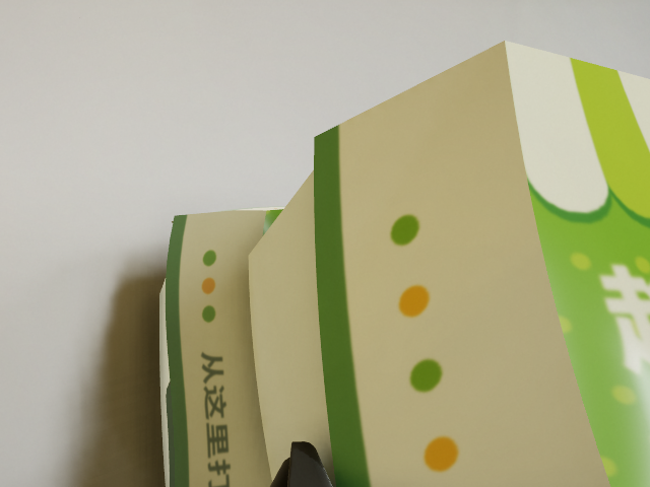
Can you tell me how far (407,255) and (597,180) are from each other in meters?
0.026

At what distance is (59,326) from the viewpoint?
19.3 cm

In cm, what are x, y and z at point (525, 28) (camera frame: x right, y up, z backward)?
(10.0, 10.8, -36.0)

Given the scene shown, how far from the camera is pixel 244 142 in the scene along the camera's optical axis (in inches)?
9.67

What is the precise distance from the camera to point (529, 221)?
0.281 feet

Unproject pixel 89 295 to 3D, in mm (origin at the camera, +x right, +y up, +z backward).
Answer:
(-67, -15, -200)

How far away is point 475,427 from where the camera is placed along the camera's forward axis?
3.33 inches

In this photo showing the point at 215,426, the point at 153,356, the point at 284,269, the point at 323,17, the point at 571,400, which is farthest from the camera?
the point at 323,17

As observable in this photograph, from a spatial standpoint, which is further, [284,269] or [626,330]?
[284,269]

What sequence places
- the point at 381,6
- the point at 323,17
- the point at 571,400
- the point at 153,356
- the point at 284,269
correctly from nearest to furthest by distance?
1. the point at 571,400
2. the point at 284,269
3. the point at 153,356
4. the point at 323,17
5. the point at 381,6

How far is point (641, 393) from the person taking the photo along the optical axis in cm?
8.1

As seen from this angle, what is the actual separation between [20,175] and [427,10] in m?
0.200

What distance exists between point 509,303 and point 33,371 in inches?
5.65

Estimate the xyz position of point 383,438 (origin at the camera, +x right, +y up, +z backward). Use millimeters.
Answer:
(7, -25, -91)

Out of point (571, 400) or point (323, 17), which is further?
point (323, 17)

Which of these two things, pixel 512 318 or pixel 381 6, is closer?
pixel 512 318

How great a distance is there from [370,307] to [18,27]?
0.171m

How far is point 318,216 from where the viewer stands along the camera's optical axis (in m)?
0.106

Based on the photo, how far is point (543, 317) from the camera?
0.271 ft

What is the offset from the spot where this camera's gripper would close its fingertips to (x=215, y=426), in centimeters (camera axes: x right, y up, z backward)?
(-1.9, -0.2, -4.0)

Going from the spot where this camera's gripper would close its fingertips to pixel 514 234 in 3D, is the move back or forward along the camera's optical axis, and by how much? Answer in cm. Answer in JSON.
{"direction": "back", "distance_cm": 2.3}

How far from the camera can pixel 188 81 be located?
9.49 inches

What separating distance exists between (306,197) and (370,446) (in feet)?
0.147

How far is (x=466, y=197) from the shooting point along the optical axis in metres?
0.091

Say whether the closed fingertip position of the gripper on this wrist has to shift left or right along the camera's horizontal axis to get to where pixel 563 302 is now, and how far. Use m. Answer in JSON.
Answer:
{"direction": "right", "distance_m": 0.031}

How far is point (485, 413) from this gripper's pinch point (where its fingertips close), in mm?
38

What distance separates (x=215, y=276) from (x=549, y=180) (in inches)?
3.48
